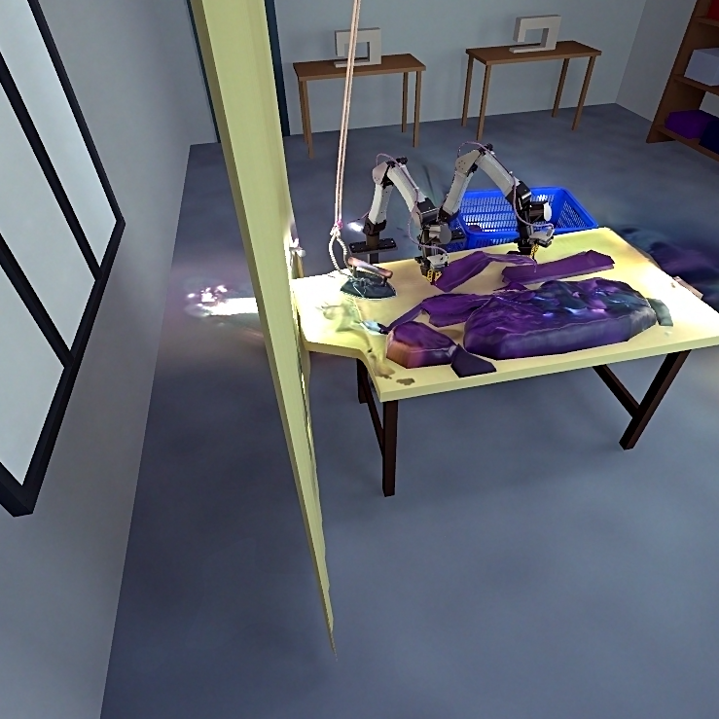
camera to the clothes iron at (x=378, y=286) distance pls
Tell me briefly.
191 cm, roughly.
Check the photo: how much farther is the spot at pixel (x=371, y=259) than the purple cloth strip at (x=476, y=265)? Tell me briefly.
Just about 37 cm.
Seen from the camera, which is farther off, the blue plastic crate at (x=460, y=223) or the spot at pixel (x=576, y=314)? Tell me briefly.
That's the blue plastic crate at (x=460, y=223).
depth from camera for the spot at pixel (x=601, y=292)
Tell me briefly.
Estimated at 175 cm.
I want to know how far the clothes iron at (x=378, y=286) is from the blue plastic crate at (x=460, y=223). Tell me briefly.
I get 68 cm.
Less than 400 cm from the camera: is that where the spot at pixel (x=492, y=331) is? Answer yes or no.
yes
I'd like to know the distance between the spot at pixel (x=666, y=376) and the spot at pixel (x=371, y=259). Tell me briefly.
They're about 130 cm apart.
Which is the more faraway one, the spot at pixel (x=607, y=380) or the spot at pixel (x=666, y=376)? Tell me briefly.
The spot at pixel (x=607, y=380) is deeper.
